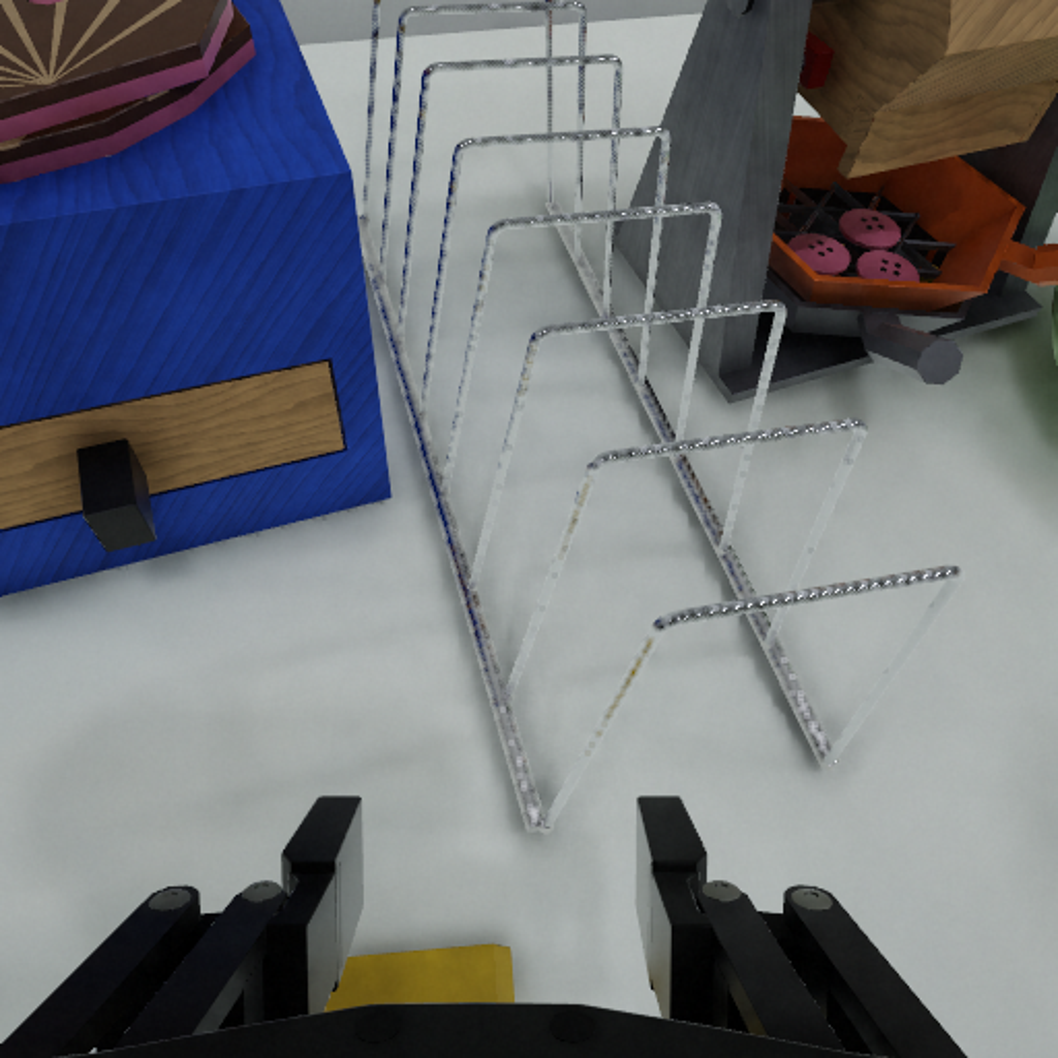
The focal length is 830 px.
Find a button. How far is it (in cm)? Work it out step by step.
Pixel: (862, 228)
Edges: (839, 219), (898, 238)
Size in pixels = sqrt((898 - 839)^2 + (238 - 219)^2) = 62 px
Physical size ≈ 2.3 cm
Distance = focal length * physical size / size in pixels = 830 * 2.3 / 62 = 30.8 cm
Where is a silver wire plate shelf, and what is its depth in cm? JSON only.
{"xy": [736, 577], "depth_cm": 25.4}
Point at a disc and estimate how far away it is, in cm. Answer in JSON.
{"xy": [36, 153], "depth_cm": 16.1}
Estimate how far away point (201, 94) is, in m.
0.181
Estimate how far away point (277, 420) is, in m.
0.222
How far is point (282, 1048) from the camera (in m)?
0.066
